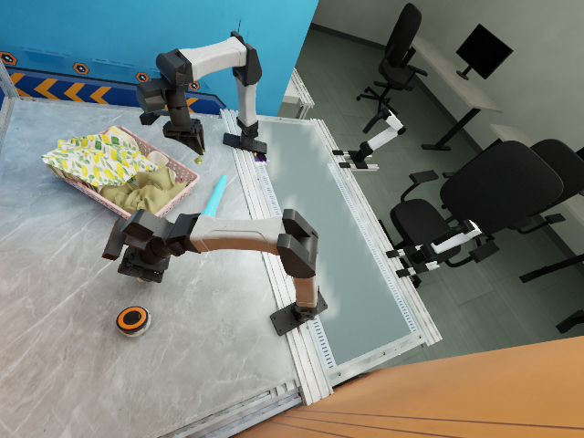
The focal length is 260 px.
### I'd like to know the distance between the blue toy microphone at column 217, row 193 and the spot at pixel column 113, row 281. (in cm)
41.3

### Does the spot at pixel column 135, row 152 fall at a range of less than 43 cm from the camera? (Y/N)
N

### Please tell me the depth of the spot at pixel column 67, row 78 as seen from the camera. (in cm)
95.6

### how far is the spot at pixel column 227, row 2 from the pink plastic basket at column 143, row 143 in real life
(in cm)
58.2

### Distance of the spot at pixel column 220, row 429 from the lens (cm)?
65.7

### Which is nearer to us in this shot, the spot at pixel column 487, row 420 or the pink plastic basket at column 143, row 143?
spot at pixel column 487, row 420

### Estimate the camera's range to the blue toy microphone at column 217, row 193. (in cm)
94.3

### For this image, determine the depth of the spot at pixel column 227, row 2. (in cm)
91.9

